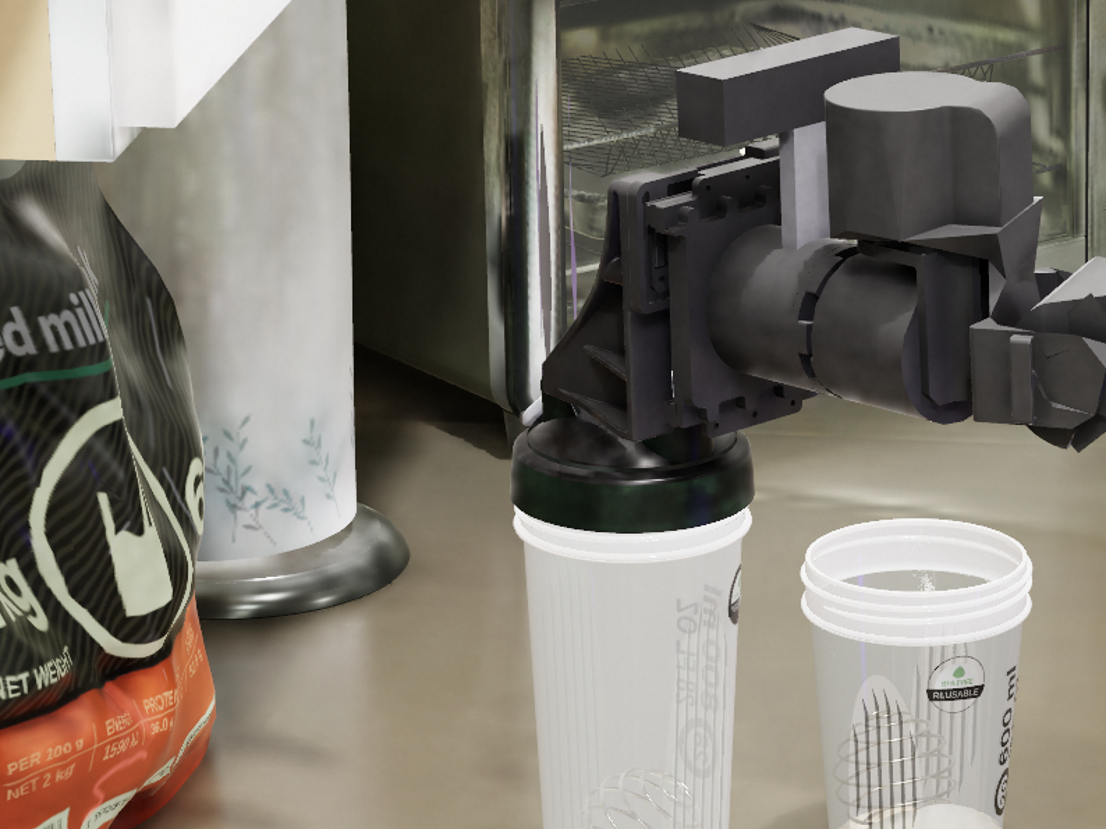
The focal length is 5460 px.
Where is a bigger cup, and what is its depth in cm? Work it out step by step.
Position in the image: (652, 634)
Edge pixels: (536, 725), (732, 726)
Size in the image = sqrt((732 - 536)^2 + (726 - 725)^2) = 196 px
Real size: about 7.7 cm
Depth = focal length * real size / size in the image = 5460 * 7.7 / 196 = 214.5 cm
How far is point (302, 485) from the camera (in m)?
2.540
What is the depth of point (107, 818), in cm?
223.1
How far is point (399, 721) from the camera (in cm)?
240.4
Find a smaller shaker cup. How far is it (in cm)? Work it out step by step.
Position in the image: (883, 714)
Edge pixels: (818, 705), (1013, 705)
Size in the image = 1013 - 818 = 195 px
Real size: about 7.8 cm
Depth = focal length * real size / size in the image = 5460 * 7.8 / 195 = 218.4 cm
